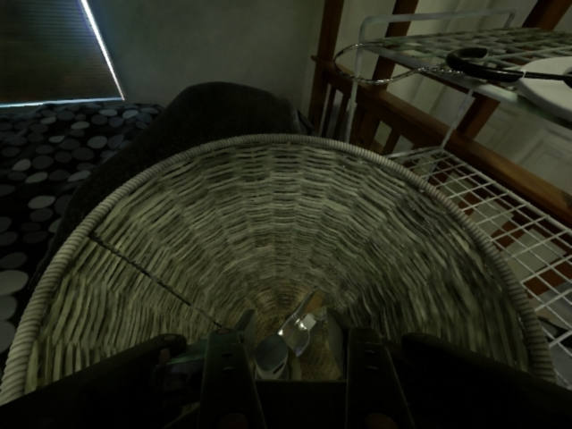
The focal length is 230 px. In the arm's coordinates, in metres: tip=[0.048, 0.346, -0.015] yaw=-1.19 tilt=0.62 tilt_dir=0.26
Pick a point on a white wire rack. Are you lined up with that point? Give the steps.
White wire rack: at (461, 163)
Spot straight below the gripper: (284, 349)
Error right in the picture ≈ 0.320 m
Error up in the picture ≈ 0.308 m
Picture right, in the arm's axes = (cos(yaw), sin(yaw)) = (cos(-1.19), sin(-1.19)) = (0.372, -0.928)
Picture up, in the arm's axes = (-sin(yaw), cos(yaw)) = (0.928, 0.372)
Move = error right * picture right + error up * picture up = 0.320 * (0.372, -0.928) + 0.308 * (0.928, 0.372) = (0.405, -0.182) m
Goal = tip + move = (0.048, 0.346) + (0.405, -0.182) = (0.453, 0.164) m
Distance to move = sqrt(0.405^2 + (-0.182)^2) = 0.444 m
Lined up (within 0.02 m)? 0.444 >= 0.02, so no
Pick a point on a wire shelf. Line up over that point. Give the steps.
Wire shelf: at (399, 57)
Spot straight below the gripper: (284, 349)
Error right in the picture ≈ 0.087 m
Error up in the picture ≈ 0.193 m
Picture right, in the arm's axes = (cos(yaw), sin(yaw)) = (cos(-1.19), sin(-1.19)) = (0.372, -0.928)
Picture up, in the arm's axes = (-sin(yaw), cos(yaw)) = (0.928, 0.372)
Move = error right * picture right + error up * picture up = 0.087 * (0.372, -0.928) + 0.193 * (0.928, 0.372) = (0.211, -0.009) m
Goal = tip + move = (0.048, 0.346) + (0.211, -0.009) = (0.259, 0.337) m
Distance to move = sqrt(0.211^2 + (-0.009)^2) = 0.211 m
Lined up to begin with (within 0.02 m)? 0.211 >= 0.02, so no
